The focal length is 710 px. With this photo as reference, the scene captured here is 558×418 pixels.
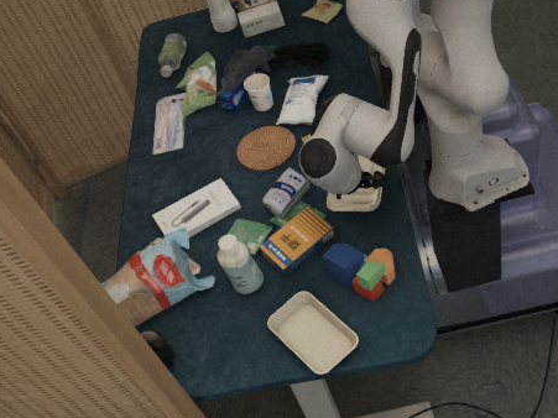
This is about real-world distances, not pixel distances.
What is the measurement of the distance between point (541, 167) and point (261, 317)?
3.349 ft

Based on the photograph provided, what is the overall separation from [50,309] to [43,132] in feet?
6.074

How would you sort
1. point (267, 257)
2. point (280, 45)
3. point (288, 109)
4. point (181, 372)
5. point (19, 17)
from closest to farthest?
point (181, 372)
point (267, 257)
point (288, 109)
point (280, 45)
point (19, 17)

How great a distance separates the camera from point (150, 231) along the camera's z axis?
1.754 metres

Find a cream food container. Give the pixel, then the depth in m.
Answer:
(298, 328), 1.473 m

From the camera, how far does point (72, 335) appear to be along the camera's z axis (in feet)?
3.879

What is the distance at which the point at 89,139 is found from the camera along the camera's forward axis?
9.597 feet

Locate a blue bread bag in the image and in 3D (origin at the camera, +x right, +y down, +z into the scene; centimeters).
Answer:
(150, 285), at (-27.0, 15.9, 152.5)

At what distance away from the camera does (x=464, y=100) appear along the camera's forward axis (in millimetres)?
1296

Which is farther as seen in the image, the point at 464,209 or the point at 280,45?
the point at 280,45

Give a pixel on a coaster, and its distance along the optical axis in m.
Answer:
(276, 145), 1.834 m

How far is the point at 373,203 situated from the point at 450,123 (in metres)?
0.246

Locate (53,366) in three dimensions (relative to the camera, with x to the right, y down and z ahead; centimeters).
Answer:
(-38.6, 27.0, 125.7)

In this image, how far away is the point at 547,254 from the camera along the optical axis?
184.2cm

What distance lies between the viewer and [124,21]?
8.764 feet

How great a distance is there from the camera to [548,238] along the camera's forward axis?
6.097 ft

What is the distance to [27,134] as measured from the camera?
2.793 m

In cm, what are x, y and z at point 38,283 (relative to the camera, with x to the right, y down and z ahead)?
(-35.1, 10.8, 106.5)

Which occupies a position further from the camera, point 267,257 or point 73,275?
point 267,257

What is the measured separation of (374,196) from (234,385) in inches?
19.29

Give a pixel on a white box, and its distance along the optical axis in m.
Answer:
(215, 208), 1.726 m
